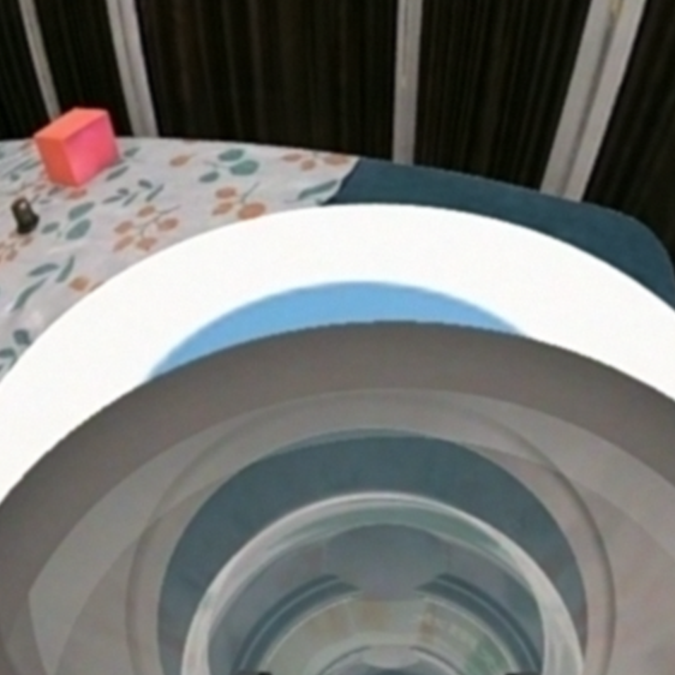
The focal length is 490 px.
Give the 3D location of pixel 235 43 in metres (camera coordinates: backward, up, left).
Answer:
(-0.724, 0.500, 0.185)

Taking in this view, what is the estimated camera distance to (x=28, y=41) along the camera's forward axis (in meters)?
0.86

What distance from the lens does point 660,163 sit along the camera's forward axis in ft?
1.42

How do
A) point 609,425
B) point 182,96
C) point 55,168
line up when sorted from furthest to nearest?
point 182,96 → point 55,168 → point 609,425

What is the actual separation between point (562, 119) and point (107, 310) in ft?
1.98

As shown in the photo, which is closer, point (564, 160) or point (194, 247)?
point (194, 247)

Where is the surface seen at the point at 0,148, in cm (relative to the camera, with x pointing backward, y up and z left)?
(-65.0, 32.2, 57.2)

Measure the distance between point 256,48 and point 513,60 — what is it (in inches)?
17.20

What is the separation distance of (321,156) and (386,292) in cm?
53.4

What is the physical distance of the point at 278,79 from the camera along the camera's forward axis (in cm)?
80.7

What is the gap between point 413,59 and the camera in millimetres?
847

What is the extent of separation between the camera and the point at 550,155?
533 mm

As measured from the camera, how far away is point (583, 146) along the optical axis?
1.615ft

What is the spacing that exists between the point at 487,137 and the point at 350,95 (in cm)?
33.3

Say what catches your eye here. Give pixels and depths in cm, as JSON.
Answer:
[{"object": "orange red cube", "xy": [86, 137], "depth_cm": 49.2}]

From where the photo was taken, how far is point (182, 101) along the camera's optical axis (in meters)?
0.76

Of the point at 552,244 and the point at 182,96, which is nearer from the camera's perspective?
the point at 552,244

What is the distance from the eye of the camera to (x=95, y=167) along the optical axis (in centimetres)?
52.2
